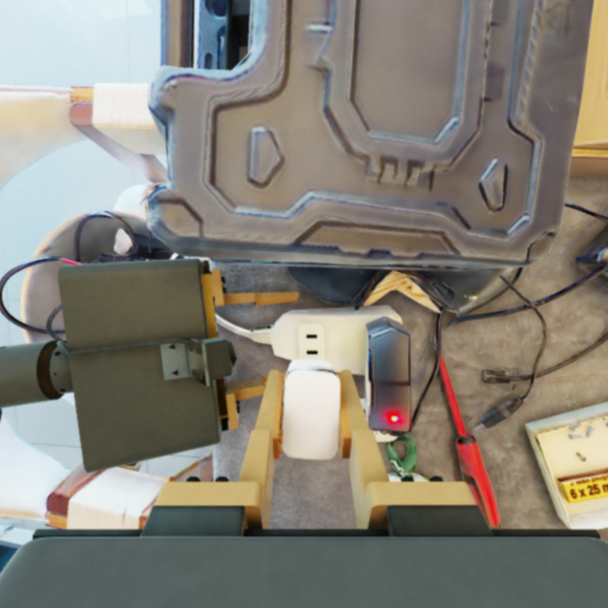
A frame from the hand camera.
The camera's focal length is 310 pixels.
Quick one: the black power adapter at (390, 340) or the white phone charger at (317, 436), which is farther out from the camera? Answer: the black power adapter
need distance the spot at (295, 514) to the black power adapter at (390, 340) Answer: approx. 21.2 centimetres
Need depth of the small yellow block at (569, 485) from the camera. Answer: approx. 23.9 centimetres
